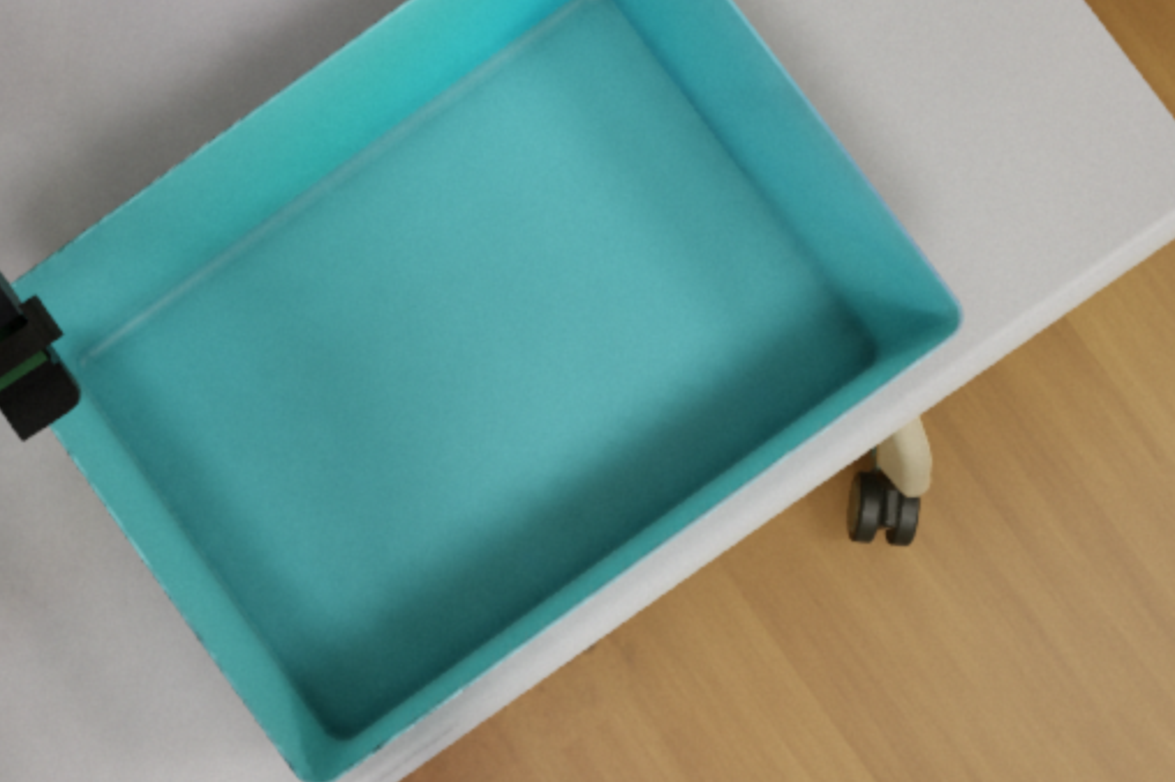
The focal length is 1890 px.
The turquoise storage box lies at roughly 88.3 cm from the camera.
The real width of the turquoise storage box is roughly 34.6 cm.
